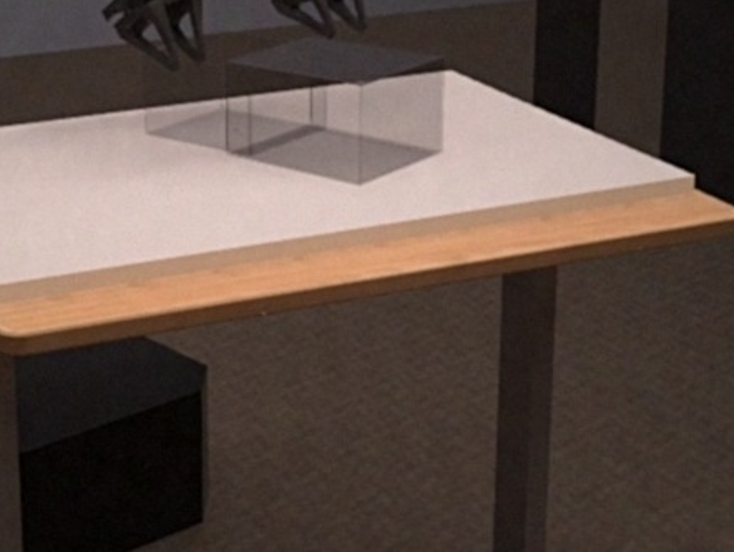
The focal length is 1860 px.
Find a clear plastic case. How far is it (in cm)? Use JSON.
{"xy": [303, 128], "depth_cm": 199.0}
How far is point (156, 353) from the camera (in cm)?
275.6
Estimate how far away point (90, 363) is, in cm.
272.3
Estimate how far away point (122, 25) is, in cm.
207.5
